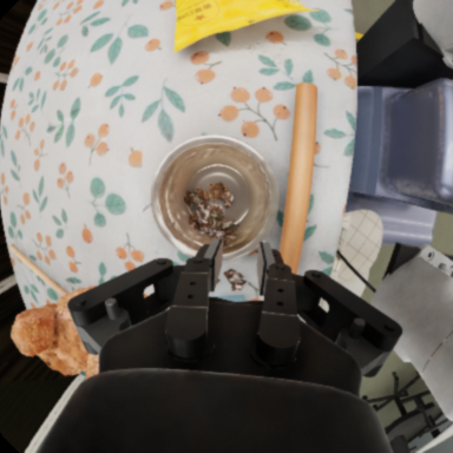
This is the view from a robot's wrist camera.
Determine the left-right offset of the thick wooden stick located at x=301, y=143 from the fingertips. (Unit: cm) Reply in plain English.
For the fingers to line up with the thick wooden stick located at x=301, y=143, the hand should shift 6.2 cm to the right.
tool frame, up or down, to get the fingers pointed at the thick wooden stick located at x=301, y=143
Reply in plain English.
For pointing at the thick wooden stick located at x=301, y=143, the required vertical shift in the gripper's frame is up.
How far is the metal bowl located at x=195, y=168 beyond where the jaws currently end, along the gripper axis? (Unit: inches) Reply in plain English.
The approach-axis offset between the TCP and the metal bowl located at x=195, y=168 is 4.5 in.
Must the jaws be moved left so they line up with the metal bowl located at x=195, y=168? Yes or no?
Yes.
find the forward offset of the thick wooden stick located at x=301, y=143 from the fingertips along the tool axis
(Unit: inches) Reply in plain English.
The approach-axis offset between the TCP and the thick wooden stick located at x=301, y=143 is 3.8 in.
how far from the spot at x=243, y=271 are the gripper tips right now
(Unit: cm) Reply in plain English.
The Euclidean distance from the gripper fingertips to the spot at x=243, y=271 is 14.1 cm.
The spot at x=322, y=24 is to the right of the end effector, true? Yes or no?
Yes.
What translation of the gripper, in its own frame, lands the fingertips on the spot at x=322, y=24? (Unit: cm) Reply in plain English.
Using the gripper's own axes, the move from the fingertips to the spot at x=322, y=24 is 10.6 cm to the right, 27.0 cm up and 12.5 cm forward.
